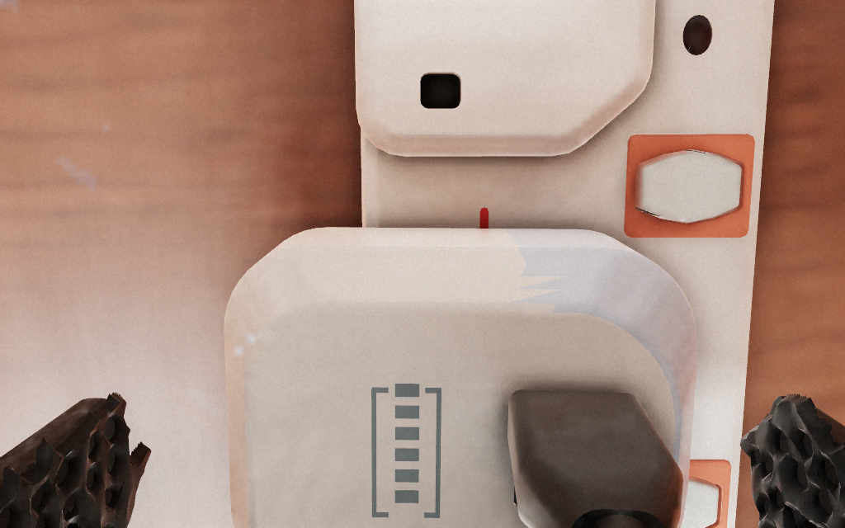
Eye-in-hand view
Query: Would the gripper still be short of pixel (771, 50) after advancing 100 millimetres in the direction it points?
Result: no
Query: Robot, is pixel (7, 384) under 40 millimetres from your finger tips?
Result: no
Query: how much do we shift the wrist sideways to center the fingers on pixel (771, 50)
Don't use digits.
Result: sixty-three millimetres right
Query: How far away along the pointing direction is pixel (798, 296) from the gripper fingertips? Don't use digits.
Result: forty-six millimetres
